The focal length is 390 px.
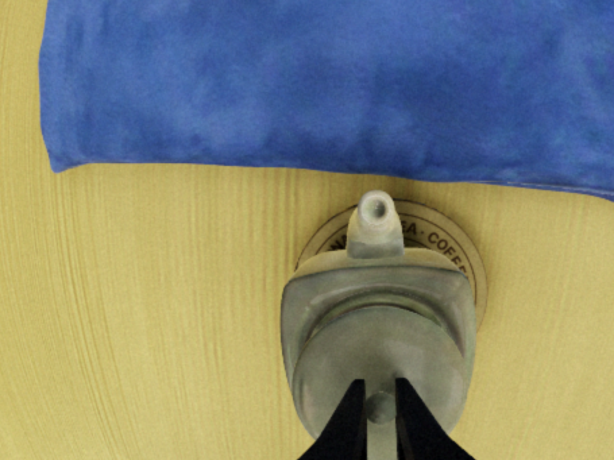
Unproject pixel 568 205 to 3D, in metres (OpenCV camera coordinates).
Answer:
(0.127, -0.015, 0.163)

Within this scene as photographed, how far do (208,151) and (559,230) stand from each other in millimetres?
167

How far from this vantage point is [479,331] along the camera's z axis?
18.2cm

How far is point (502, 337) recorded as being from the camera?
0.181m

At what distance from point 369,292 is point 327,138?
0.063 m

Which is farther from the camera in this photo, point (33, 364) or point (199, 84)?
point (33, 364)

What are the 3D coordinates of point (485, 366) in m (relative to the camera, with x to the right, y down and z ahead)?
(0.094, 0.072, 0.185)

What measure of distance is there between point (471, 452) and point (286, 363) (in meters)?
0.156

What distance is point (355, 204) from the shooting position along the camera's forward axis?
18.1cm

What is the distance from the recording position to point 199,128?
15.3 centimetres

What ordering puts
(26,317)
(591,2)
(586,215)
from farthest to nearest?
(26,317) → (586,215) → (591,2)

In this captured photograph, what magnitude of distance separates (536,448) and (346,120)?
22.3 cm

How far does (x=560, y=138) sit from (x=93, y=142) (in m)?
0.197

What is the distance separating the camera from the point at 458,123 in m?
0.134

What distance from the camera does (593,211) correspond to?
161mm

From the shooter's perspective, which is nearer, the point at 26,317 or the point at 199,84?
the point at 199,84

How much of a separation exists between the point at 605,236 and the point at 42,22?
35.2cm

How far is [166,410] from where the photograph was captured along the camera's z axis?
0.224 metres

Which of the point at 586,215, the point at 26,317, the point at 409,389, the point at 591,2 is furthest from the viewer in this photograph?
the point at 26,317

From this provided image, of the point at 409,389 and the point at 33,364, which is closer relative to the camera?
the point at 409,389

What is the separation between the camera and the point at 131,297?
211 millimetres

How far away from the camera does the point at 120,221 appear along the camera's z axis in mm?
203

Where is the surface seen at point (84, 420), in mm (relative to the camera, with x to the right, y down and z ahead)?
(-174, 135, 241)
